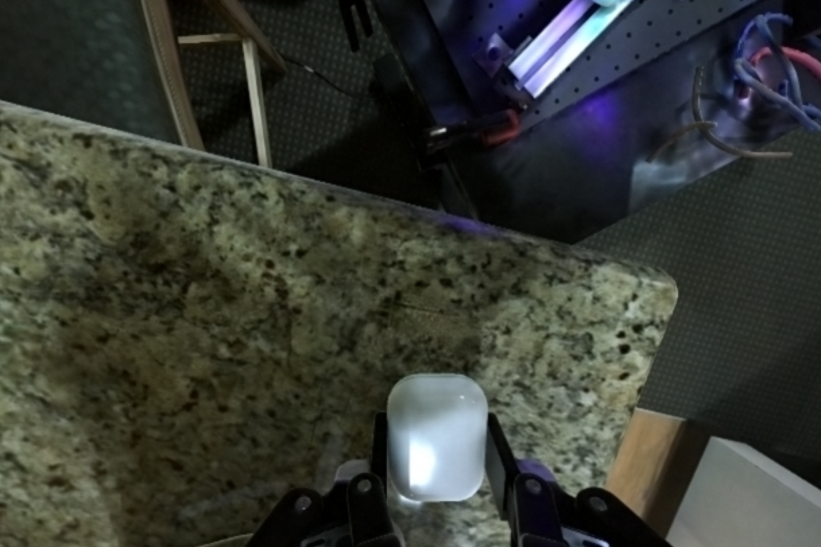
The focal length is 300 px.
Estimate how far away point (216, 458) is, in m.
0.179
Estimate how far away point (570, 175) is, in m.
0.377
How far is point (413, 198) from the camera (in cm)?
110.4
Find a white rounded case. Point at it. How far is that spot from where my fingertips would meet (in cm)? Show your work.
Where the fingertips would meet: at (434, 426), depth ≈ 15.0 cm
White rounded case: at (426, 457), depth ≈ 13.0 cm
Forward = object depth − fingertip depth = 13.0 − 15.0 = -2.0 cm
Right of the fingertips ≈ -0.5 cm
Down from the fingertips ≈ 0.3 cm
Distance = √(forward² + right² + down²) = √((-2.0)² + (-0.5)² + 0.3²) = 2.1 cm
